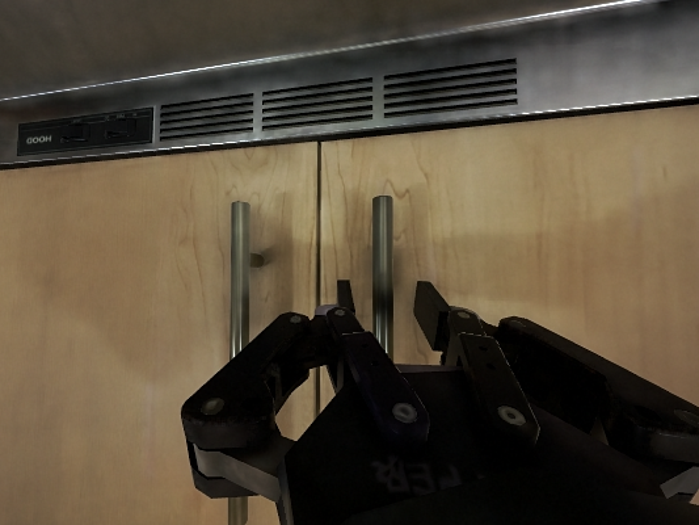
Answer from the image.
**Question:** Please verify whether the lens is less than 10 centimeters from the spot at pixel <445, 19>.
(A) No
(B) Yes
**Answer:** (A) No

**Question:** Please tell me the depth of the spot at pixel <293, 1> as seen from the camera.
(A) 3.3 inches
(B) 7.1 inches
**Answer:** (B) 7.1 inches

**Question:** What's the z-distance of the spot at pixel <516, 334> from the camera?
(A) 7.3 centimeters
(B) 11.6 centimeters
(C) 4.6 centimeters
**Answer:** (B) 11.6 centimeters

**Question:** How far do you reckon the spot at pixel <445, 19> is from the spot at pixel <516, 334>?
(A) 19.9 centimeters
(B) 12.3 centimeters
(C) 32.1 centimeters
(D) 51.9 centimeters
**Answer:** (A) 19.9 centimeters

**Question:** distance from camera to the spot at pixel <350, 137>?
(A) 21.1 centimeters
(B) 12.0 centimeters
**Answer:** (A) 21.1 centimeters

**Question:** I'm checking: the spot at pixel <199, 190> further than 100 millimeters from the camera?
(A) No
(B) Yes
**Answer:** (B) Yes

